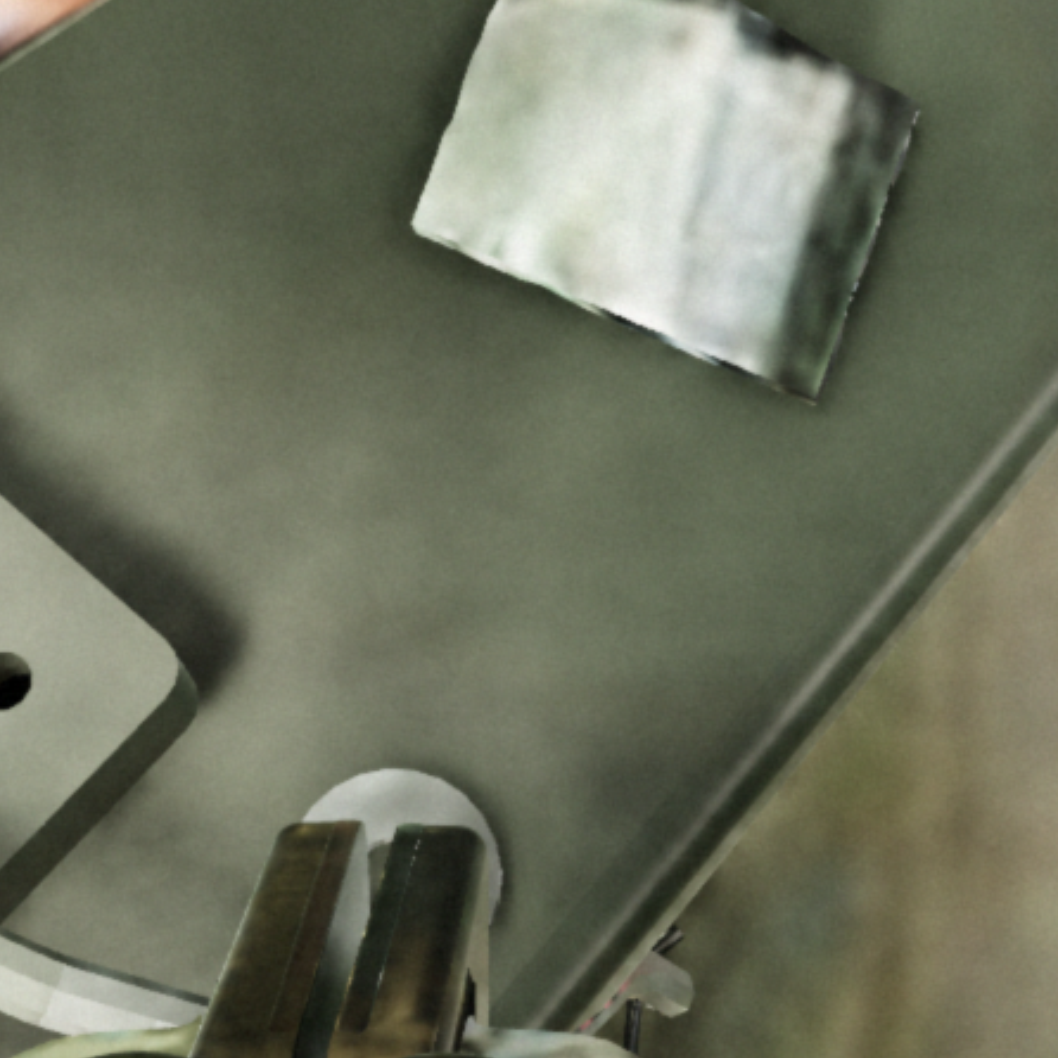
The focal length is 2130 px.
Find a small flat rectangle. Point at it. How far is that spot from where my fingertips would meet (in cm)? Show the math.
Where the fingertips would meet: at (387, 947), depth ≈ 15.7 cm
Small flat rectangle: at (622, 193), depth ≈ 22.5 cm
Forward = object depth − fingertip depth = 22.5 − 15.7 = 6.8 cm
Right of the fingertips ≈ 1.7 cm
Down from the fingertips ≈ -6.3 cm
Distance = √(forward² + right² + down²) = √(6.8² + 1.7² + (-6.3)²) = 9.4 cm
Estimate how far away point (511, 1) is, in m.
0.23
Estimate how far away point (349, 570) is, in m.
0.21
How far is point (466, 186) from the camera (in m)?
0.23
